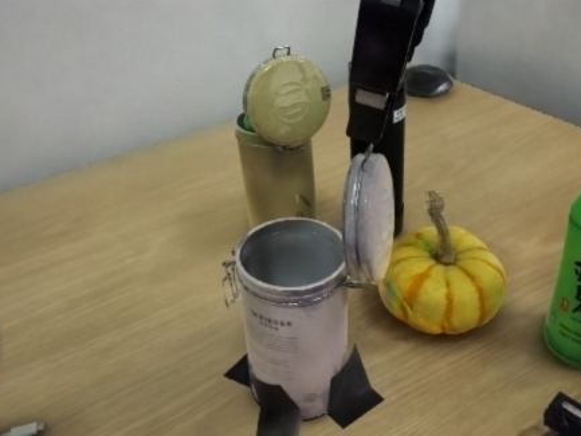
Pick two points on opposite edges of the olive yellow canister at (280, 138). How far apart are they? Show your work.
Real size ≈ 8.8 cm
Opposite edges: (235, 134), (311, 142)
Size in pixels = √((311 - 235)² + (142 - 134)²) = 76 px
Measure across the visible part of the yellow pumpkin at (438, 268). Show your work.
Real size ≈ 12.2 cm
Opposite edges: (396, 241), (499, 307)
Size in pixels = √((499 - 396)² + (307 - 241)²) = 122 px
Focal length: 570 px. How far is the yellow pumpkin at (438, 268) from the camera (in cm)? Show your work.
Distance = focal length · real size / size in pixels = 570 · 12.2 / 122 = 57.0 cm
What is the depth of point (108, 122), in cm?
101.5
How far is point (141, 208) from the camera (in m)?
0.812
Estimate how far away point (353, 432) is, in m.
0.488
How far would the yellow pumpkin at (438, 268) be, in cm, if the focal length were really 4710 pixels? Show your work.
Distance = focal length · real size / size in pixels = 4710 · 12.2 / 122 = 471.0 cm
